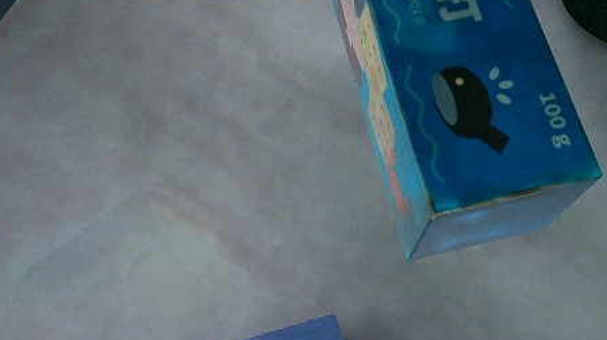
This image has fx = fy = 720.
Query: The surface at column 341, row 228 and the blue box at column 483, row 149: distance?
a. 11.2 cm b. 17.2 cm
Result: b
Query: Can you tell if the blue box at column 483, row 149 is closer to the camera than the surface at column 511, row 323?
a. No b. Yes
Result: b
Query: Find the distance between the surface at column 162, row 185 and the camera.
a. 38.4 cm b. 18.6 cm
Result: a
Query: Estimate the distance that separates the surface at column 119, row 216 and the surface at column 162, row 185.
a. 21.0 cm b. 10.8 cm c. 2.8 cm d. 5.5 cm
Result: c
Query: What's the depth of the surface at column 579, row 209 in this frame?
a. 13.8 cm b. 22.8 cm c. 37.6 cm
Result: c
